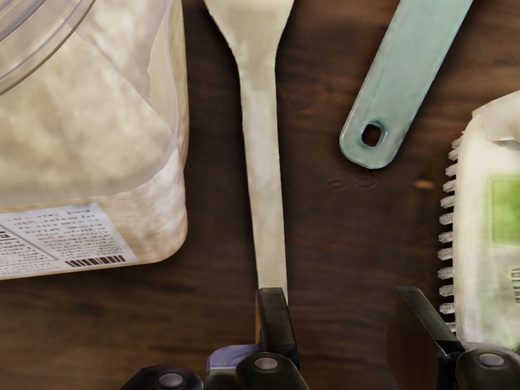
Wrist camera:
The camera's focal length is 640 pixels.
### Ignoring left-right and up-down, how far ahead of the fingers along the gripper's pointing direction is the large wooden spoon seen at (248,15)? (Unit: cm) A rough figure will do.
About 11 centimeters

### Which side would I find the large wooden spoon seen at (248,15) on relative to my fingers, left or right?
Left

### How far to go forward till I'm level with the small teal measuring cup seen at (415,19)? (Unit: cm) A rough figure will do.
About 9 centimeters

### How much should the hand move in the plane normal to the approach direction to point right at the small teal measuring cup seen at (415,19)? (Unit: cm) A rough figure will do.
Right: 4 centimeters, up: 7 centimeters

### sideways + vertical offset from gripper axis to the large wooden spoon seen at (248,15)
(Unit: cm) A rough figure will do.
Left: 2 centimeters, up: 7 centimeters

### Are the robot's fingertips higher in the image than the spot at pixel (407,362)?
Yes

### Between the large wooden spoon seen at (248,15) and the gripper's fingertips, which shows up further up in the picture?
The large wooden spoon seen at (248,15)

